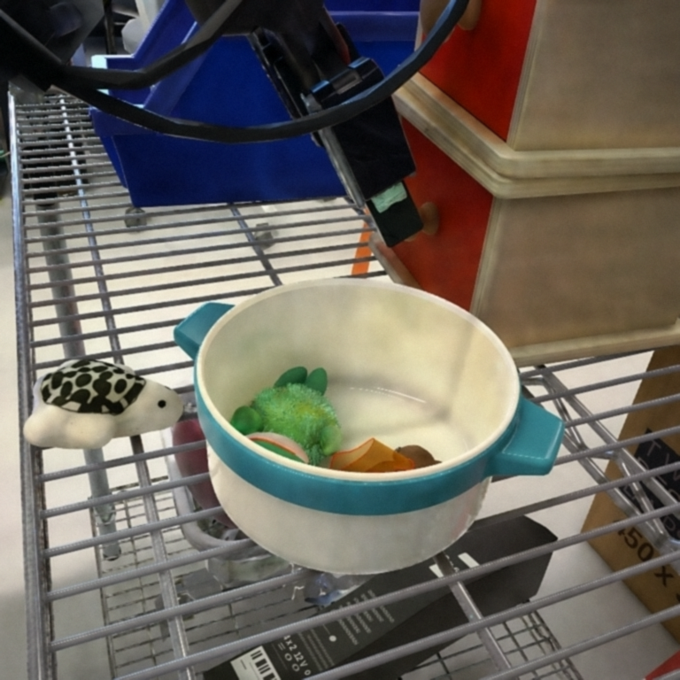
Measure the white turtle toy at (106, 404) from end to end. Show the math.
Physical span: about 6.3 cm
Edges: (33, 402), (183, 408)
Apparent span = sqrt((183 - 33)^2 + (408 - 402)^2) = 150 px
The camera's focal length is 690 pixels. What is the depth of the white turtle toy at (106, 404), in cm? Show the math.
Distance = focal length * physical span / apparent span = 690 * 6.3 / 150 = 29.0 cm
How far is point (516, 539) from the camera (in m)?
0.870
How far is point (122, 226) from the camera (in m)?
1.999
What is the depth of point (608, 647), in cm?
103.2
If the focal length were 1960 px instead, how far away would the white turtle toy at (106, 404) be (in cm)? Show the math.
Distance = focal length * physical span / apparent span = 1960 * 6.3 / 150 = 82.3 cm
